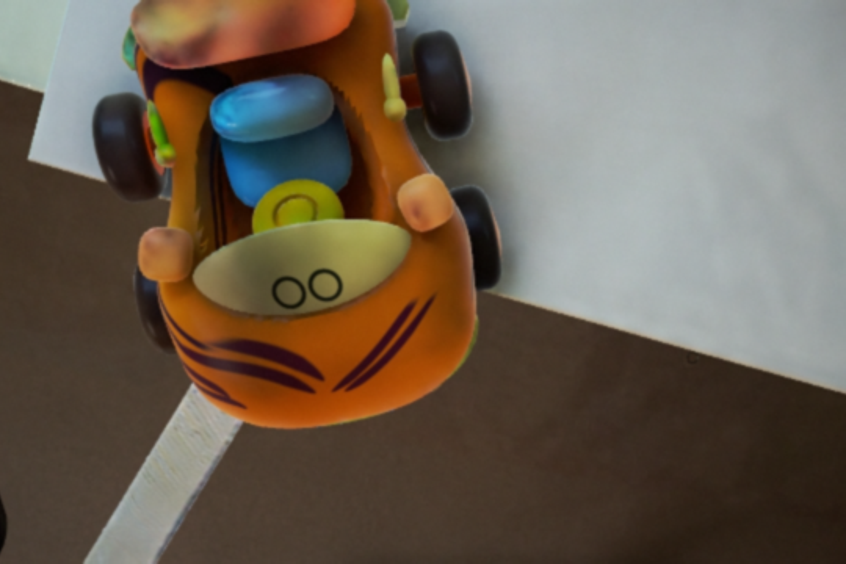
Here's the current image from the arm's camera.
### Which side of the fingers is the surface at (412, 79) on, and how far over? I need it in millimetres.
For the fingers to line up with the surface at (412, 79), the hand should shift 16 millimetres to the left.

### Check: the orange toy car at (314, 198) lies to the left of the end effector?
yes

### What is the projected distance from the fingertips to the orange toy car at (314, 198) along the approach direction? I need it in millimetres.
To be level with the orange toy car at (314, 198), the gripper must still advance 136 millimetres.

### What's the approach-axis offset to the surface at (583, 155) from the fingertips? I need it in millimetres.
The fingertips would draw even with the surface at (583, 155) after a forward move of 191 millimetres.

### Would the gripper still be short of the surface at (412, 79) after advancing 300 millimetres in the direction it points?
no

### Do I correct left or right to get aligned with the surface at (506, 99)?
To center on the surface at (506, 99), the arm must translate right.

